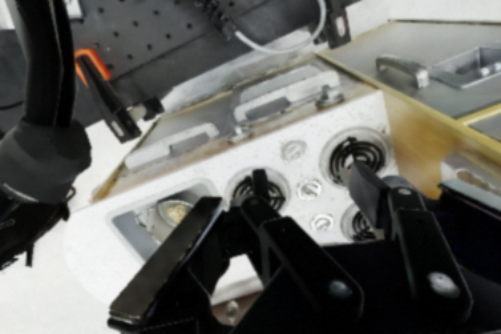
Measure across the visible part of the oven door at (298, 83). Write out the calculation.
Physical span ≈ 30.0 cm
Endpoints: (230, 111), (337, 68)
Span in the image = √((337 − 230)² + (111 − 68)²) = 115 px
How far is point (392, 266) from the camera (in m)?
0.08
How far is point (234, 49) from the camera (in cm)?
32.6
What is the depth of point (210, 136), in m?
0.66
